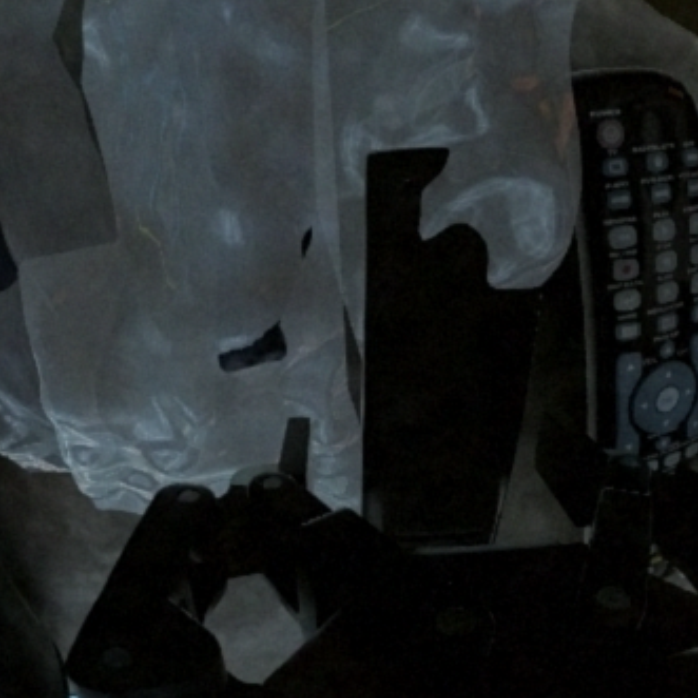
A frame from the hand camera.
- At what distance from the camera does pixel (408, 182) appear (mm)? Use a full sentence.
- Relative to the camera, pixel (408, 182) sits at a depth of 126 mm.
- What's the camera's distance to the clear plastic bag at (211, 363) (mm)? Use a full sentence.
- The photo places the clear plastic bag at (211, 363) at a depth of 117 mm.
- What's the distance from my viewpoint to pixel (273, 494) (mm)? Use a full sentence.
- From where the picture was taken, pixel (273, 494) is about 110 mm away.
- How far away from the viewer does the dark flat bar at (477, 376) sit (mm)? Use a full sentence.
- From the viewpoint of this photo, the dark flat bar at (477, 376) is 146 mm away.
